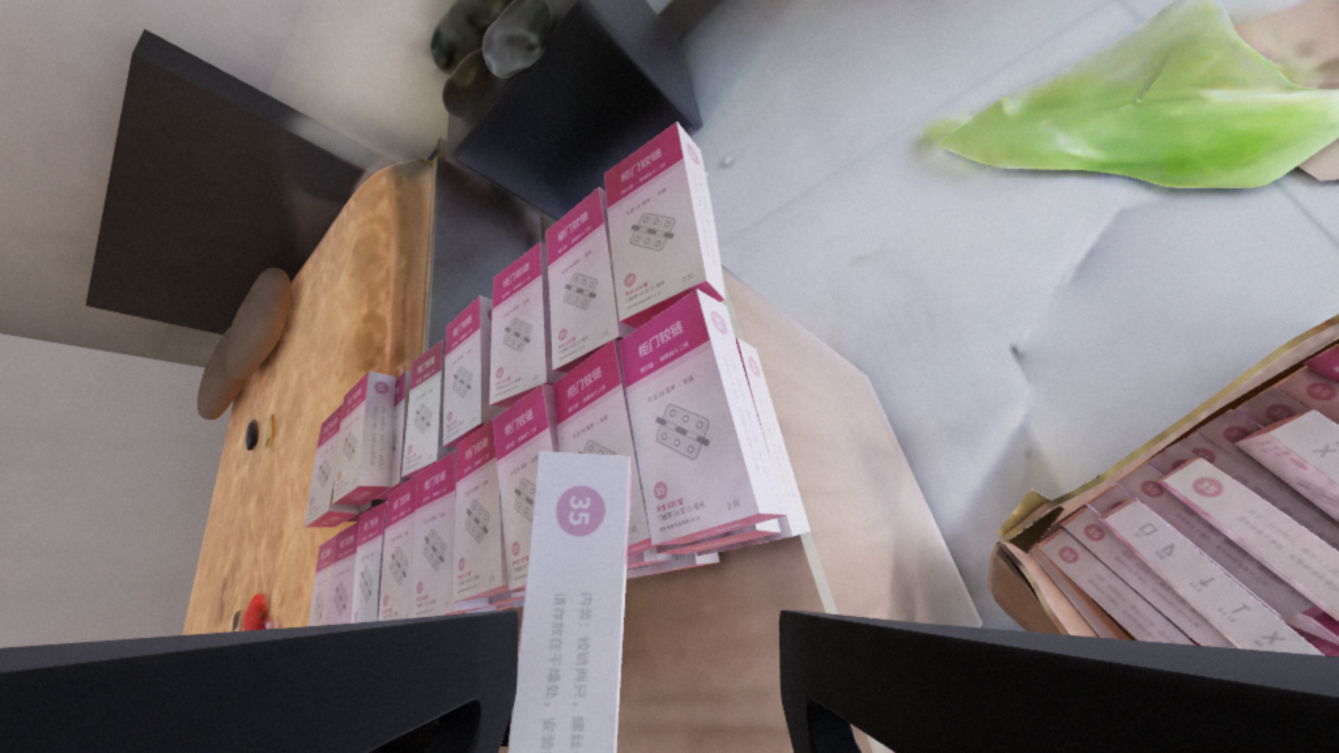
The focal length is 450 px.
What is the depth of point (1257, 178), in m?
0.517
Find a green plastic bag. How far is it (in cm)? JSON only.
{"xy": [1150, 126], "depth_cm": 57.3}
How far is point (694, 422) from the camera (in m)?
0.226
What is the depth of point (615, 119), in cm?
109.6
